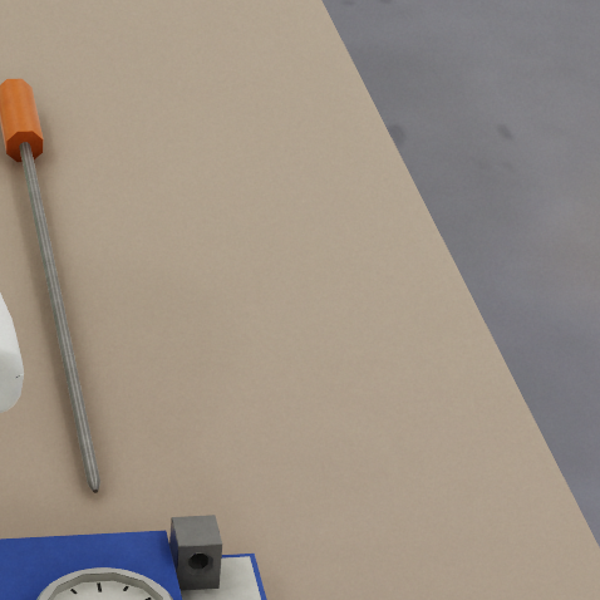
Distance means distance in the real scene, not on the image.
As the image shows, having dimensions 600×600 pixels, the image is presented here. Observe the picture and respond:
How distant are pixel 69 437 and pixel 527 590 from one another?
0.18 metres

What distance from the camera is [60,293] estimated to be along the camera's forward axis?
3.650ft

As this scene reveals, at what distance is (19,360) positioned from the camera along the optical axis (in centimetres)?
70.0

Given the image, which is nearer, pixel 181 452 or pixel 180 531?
pixel 180 531

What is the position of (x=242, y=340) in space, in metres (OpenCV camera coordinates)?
(-0.023, 0.016, 1.107)

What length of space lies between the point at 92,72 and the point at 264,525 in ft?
1.13

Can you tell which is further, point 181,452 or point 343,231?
point 343,231

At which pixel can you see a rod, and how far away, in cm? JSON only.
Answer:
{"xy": [25, 144], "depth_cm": 120.2}

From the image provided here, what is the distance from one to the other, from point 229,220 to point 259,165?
50 millimetres

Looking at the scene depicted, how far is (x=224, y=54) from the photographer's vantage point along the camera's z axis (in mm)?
1308

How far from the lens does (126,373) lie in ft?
3.55

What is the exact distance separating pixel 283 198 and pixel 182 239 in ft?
0.19

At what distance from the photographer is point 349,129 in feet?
4.12

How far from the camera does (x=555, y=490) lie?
103.8cm

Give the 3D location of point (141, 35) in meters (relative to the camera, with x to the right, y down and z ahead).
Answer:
(-0.076, -0.126, 1.318)

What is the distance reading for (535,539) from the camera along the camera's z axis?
39.85 inches

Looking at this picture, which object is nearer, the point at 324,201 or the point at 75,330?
the point at 75,330

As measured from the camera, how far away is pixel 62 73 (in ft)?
4.20
